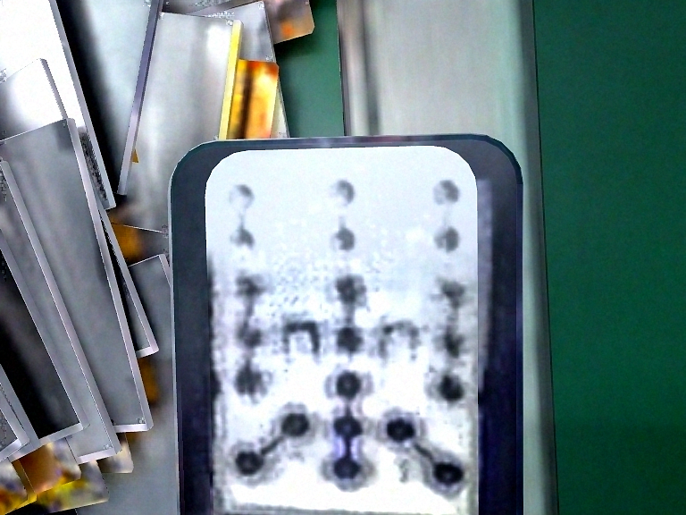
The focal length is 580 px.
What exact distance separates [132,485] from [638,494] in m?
0.13

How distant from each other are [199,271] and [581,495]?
0.412ft

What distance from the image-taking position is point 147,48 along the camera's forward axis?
0.434 ft

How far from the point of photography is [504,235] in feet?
0.25

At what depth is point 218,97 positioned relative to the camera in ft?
0.43

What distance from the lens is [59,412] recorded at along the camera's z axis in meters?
0.13

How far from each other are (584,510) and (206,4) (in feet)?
0.53

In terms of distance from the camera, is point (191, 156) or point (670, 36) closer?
point (191, 156)

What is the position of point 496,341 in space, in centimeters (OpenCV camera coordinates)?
(2.0, 1.1, 7.7)

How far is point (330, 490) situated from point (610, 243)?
107 millimetres

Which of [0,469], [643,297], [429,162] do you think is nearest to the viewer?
[429,162]

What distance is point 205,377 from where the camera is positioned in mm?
81

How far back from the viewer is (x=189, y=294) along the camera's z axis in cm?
8.0

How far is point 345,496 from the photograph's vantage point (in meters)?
0.08

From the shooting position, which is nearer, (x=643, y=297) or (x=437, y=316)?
(x=437, y=316)

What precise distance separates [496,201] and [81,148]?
0.09 meters

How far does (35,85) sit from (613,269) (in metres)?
0.15

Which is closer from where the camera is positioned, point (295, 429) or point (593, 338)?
point (295, 429)

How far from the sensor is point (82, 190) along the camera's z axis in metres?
0.12

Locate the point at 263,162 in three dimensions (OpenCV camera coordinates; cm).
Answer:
(-1.1, -1.3, 7.7)

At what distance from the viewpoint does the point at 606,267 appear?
150 mm

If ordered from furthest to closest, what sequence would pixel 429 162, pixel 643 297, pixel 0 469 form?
pixel 643 297
pixel 0 469
pixel 429 162

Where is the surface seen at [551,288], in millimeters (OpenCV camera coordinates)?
(55, 8, 151)
